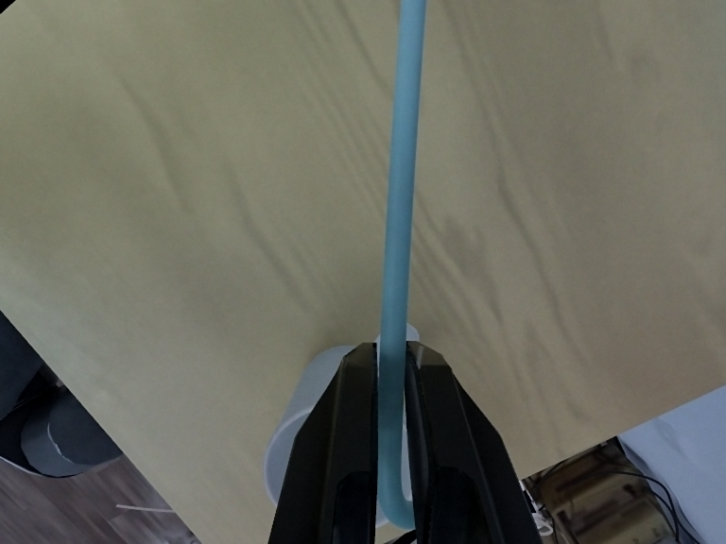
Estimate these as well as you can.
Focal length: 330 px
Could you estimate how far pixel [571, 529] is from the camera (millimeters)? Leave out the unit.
936
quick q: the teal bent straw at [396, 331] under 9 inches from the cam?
Yes.
